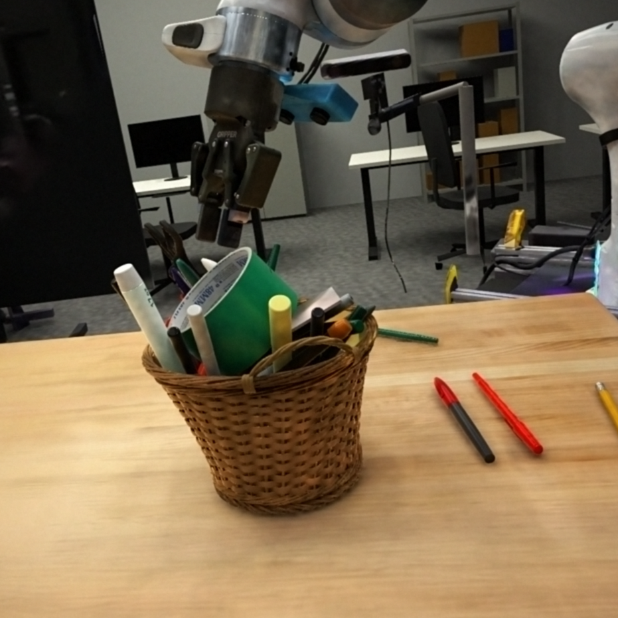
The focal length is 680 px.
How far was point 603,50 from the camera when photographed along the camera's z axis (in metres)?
0.861

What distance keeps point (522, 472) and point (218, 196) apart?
0.412 m

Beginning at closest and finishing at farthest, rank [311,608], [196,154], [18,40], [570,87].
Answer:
[311,608]
[196,154]
[570,87]
[18,40]

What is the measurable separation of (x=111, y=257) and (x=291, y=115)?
1.093 meters

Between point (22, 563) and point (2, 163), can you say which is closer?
point (22, 563)

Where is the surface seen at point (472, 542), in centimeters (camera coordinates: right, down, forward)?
(10.3, 14.8, 43.0)

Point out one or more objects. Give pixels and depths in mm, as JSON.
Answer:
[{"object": "wicker basket", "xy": [251, 433], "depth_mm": 450}]

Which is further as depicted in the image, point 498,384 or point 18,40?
point 18,40

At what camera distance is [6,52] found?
1.573 m

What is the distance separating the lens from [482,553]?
1.374 feet

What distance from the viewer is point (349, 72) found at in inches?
51.42

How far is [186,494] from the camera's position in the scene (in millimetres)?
525

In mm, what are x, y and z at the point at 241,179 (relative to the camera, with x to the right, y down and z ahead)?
(-67, -128, 670)

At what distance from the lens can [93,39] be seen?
156.1cm

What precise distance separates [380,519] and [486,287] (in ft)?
2.629

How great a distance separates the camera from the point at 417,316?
2.774ft

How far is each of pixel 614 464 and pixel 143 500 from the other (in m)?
0.353

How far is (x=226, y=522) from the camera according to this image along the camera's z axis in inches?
19.08
